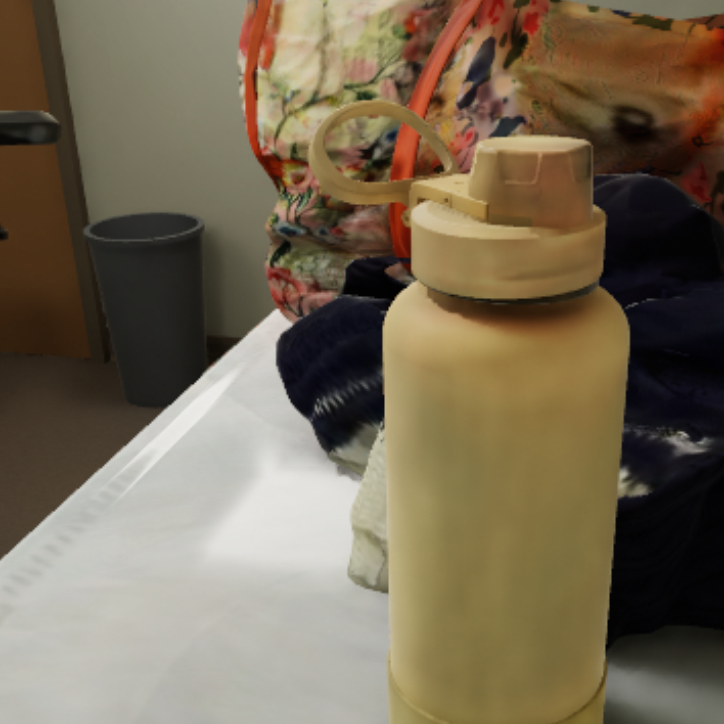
Compared with the pale yellow bottle near <489, 434>, is the dark navy clothing near <700, 487> closer to the camera? True or false?

False.

Compared with the surface at <434, 307>, is the surface at <651, 97> closer to the camera? True or false?

False.

Compared with the surface at <412, 657>, is the surface at <559, 234> closer to the camera? True or false?

True.

From this vantage point, how far off is the surface at <585, 487>? Tell me briefly.

Estimated at 335 mm.

How far is it from the surface at <461, 187> over to the surface at <416, 680>? Tell me briefly.

approx 190 mm

